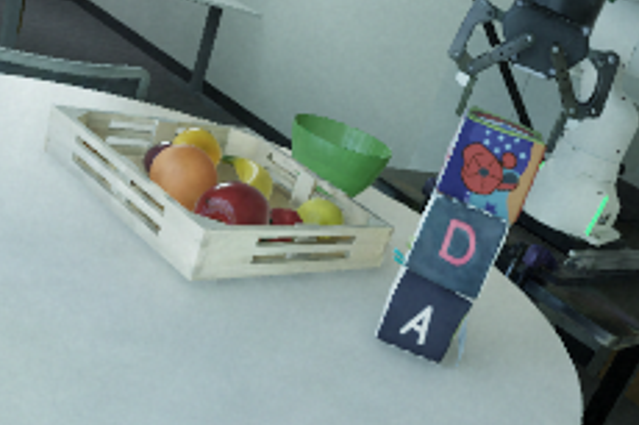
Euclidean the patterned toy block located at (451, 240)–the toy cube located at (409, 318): 9.1 cm
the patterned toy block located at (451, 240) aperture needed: 8.0 cm
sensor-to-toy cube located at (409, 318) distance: 75.5 cm
